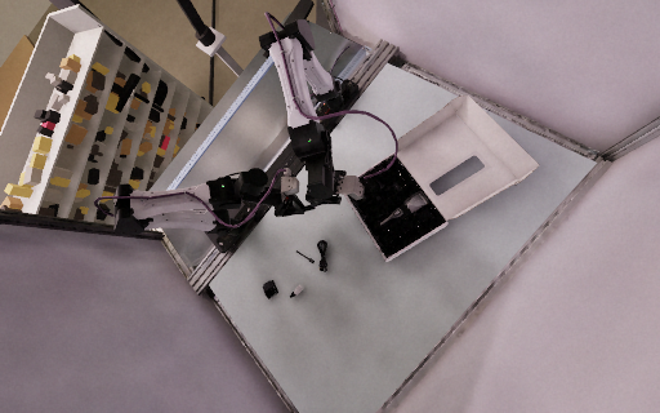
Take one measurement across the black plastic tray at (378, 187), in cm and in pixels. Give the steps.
Actual size ≈ 20.0 cm
Edges: (366, 224), (421, 187)
Apparent size = √((421 − 366)² + (224 − 187)²) = 66 px
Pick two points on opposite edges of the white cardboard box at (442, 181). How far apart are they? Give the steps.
Actual size ≈ 28.5 cm
Edges: (409, 130), (462, 213)
Apparent size = √((462 − 409)² + (213 − 130)²) = 98 px
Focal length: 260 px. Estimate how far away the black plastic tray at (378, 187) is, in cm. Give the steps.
Distance from the camera = focal length × actual size / apparent size = 260 × 20.0 / 66 = 78.8 cm
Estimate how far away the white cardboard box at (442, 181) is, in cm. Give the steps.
Distance from the camera = focal length × actual size / apparent size = 260 × 28.5 / 98 = 75.6 cm
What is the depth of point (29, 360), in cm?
52.5
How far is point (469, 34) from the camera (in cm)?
71.0
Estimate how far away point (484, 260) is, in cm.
73.2
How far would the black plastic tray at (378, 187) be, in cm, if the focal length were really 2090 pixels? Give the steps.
Distance from the camera = focal length × actual size / apparent size = 2090 × 20.0 / 66 = 633.3 cm
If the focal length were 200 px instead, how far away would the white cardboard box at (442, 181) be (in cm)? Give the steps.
Distance from the camera = focal length × actual size / apparent size = 200 × 28.5 / 98 = 58.2 cm
